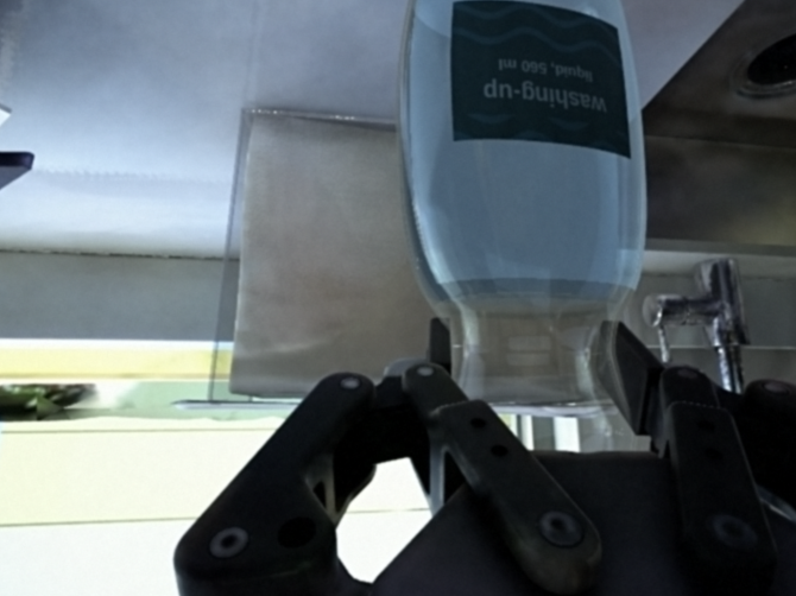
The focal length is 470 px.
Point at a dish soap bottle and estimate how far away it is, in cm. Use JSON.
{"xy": [490, 234], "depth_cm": 13.8}
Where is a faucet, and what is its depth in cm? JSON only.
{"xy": [722, 287], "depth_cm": 59.2}
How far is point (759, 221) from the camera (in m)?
0.60
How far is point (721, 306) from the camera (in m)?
0.59
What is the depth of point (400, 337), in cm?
27.7
